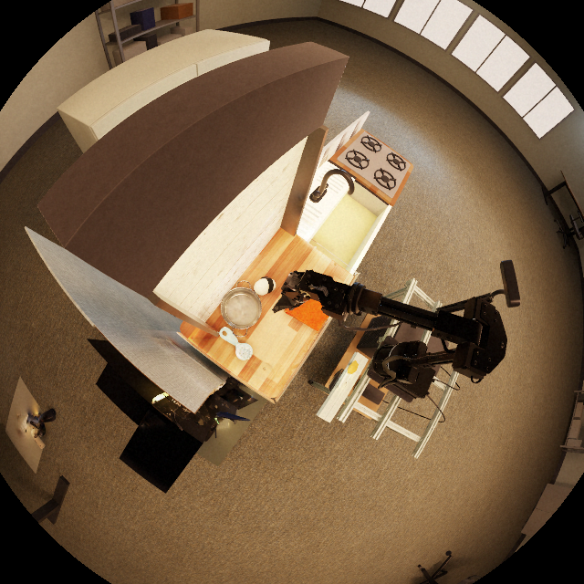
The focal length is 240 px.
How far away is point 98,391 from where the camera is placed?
835 mm

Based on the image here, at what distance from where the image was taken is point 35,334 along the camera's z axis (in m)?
0.790

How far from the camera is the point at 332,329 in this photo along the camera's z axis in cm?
113.5

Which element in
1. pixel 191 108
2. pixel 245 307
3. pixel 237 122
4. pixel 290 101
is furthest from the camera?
pixel 245 307

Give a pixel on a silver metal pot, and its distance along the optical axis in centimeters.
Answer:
(237, 305), 55.9 centimeters

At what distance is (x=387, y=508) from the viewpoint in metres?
0.932

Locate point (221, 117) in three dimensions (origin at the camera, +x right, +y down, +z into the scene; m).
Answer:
(-0.049, -0.120, 0.127)

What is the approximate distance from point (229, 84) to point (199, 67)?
0.860 meters

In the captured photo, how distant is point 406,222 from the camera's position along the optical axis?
139.8 cm

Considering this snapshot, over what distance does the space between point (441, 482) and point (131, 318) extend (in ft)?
6.435

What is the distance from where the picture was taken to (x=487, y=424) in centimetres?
118.2

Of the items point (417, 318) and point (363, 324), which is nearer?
point (417, 318)

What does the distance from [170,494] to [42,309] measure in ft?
4.145

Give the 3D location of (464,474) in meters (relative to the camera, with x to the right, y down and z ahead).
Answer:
(1.305, 1.374, 1.058)

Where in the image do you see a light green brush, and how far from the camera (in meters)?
(243, 350), 0.526 meters

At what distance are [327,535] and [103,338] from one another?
1.646m

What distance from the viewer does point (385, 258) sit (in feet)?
4.239

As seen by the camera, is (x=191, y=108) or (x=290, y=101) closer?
(x=191, y=108)

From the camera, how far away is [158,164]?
11.1cm
